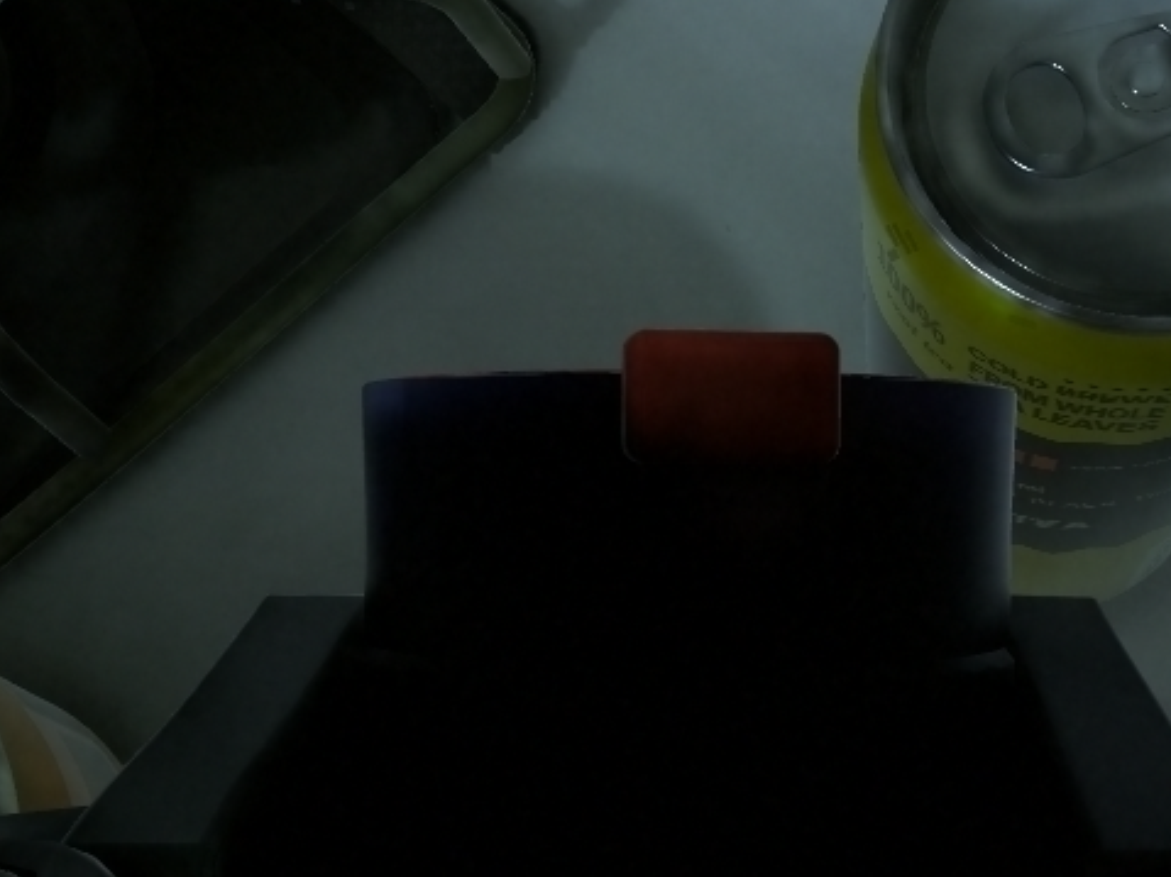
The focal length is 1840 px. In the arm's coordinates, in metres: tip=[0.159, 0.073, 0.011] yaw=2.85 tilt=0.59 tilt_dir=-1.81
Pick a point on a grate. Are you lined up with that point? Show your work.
Grate: pixel (79, 428)
Where the gripper would land: (698, 757)
Gap right in the picture ~ -0.117 m
Gap up in the picture ~ 0.083 m
Picture right, in the arm's axes = (cos(yaw), sin(yaw)) = (cos(2.85), sin(2.85)) = (-0.958, 0.287)
Picture up, in the arm's axes = (-sin(yaw), cos(yaw)) = (-0.287, -0.958)
Move = gap right * picture right + gap up * picture up = -0.117 * (-0.958, 0.287) + 0.083 * (-0.287, -0.958) = (0.088, -0.113) m
New position = tip + move = (0.159, 0.073) + (0.088, -0.113) = (0.247, -0.040) m
Distance to move = sqrt(0.088**2 + (-0.113)**2) = 0.143 m
Lined up (within 0.02 m)? 0.143 >= 0.02, so no
